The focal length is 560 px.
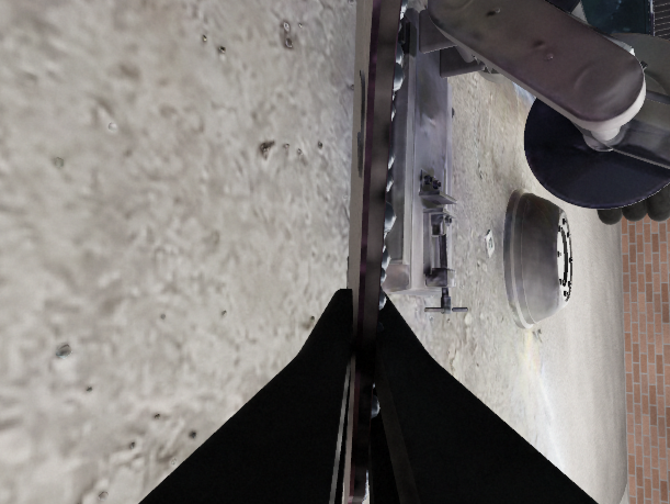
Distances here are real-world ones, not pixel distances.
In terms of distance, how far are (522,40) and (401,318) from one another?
3.544 ft

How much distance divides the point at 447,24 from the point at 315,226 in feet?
1.639

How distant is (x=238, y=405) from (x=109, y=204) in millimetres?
347

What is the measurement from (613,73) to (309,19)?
0.532 meters

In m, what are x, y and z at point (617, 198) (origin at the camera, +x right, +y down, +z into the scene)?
(0.609, -0.116, 1.214)

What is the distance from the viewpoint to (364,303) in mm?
86

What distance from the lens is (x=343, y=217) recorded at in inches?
43.13

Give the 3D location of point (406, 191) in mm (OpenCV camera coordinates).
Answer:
(151, -127, 1193)

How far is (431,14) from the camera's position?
115.0 cm

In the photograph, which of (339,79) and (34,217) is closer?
(34,217)

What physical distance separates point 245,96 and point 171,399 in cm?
44.9

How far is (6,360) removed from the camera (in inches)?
21.03

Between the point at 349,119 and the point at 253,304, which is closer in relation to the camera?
the point at 253,304

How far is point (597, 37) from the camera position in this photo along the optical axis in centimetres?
97.4

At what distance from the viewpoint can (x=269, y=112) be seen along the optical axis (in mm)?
902

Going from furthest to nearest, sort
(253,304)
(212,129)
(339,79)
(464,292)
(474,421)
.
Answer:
1. (464,292)
2. (339,79)
3. (253,304)
4. (212,129)
5. (474,421)

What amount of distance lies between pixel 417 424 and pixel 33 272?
583mm

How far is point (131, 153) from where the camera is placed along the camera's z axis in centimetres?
66.7

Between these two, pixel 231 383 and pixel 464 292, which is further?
pixel 464 292

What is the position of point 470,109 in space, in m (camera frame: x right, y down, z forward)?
(0.441, -0.462, 1.831)

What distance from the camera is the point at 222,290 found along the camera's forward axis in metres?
0.793

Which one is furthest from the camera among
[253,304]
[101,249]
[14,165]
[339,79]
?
[339,79]

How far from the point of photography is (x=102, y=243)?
24.78 inches
